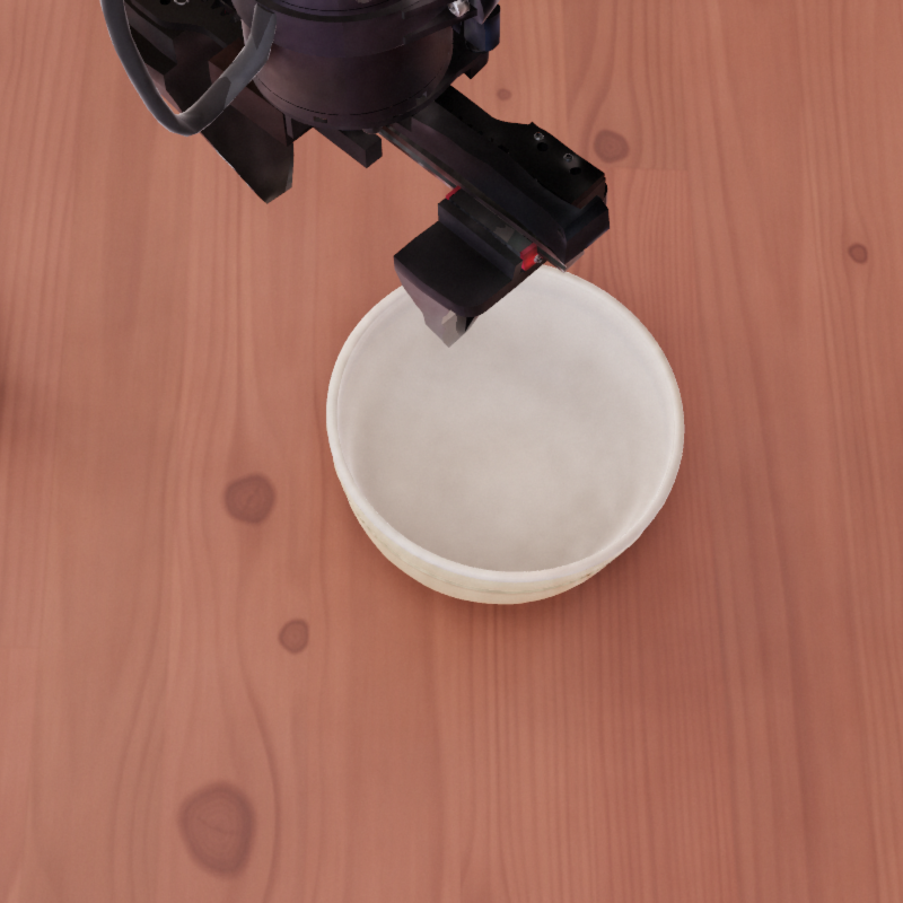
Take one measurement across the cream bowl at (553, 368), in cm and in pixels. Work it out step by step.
Real size ≈ 11.5 cm
Edges: (334, 462), (682, 412)
Apparent size = √((682 - 334)² + (462 - 412)²) = 352 px
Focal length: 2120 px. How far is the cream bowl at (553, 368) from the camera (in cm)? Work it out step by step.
Depth = focal length × real size / apparent size = 2120 × 11.5 / 352 = 69.3 cm
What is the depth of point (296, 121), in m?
0.577
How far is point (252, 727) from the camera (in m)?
0.695
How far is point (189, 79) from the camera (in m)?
0.623
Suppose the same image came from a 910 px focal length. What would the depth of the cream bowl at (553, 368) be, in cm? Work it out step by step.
Depth = focal length × real size / apparent size = 910 × 11.5 / 352 = 29.7 cm
